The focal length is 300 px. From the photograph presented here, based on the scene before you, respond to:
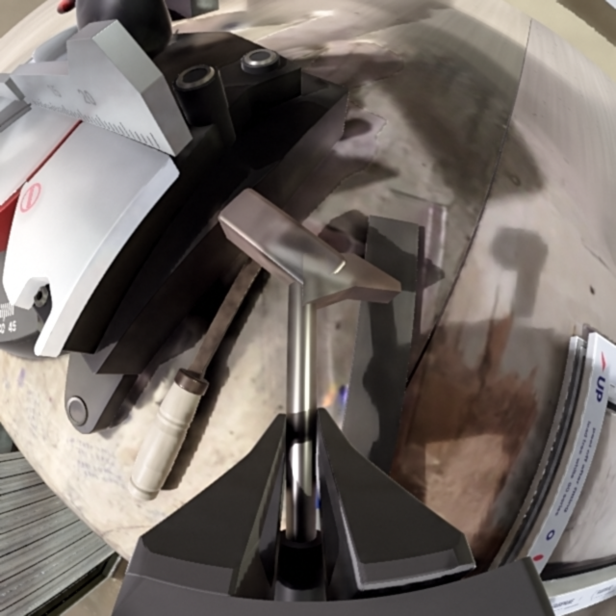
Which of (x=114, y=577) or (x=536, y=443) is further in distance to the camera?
(x=114, y=577)

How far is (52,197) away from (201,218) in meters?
0.087

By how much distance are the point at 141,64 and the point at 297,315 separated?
0.112m

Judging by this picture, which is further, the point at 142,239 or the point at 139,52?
the point at 142,239

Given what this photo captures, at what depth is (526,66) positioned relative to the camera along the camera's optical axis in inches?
10.54

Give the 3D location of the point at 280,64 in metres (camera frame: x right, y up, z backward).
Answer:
(-0.017, 0.150, -0.142)

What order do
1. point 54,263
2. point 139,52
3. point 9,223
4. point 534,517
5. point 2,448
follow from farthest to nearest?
1. point 2,448
2. point 534,517
3. point 9,223
4. point 54,263
5. point 139,52

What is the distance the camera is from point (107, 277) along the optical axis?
118 mm

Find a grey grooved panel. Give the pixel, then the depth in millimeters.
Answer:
[79, 532], 575 millimeters

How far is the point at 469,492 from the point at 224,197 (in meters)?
0.247

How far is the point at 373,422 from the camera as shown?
161 mm

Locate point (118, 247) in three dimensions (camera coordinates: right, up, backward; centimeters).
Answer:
(-8.5, 2.7, -11.5)

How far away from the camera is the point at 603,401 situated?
0.468ft

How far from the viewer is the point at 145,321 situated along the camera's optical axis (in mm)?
145

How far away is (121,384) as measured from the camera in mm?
160

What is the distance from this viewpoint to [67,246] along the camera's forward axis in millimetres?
103

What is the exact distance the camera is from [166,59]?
0.148 meters

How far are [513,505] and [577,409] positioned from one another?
0.088 meters
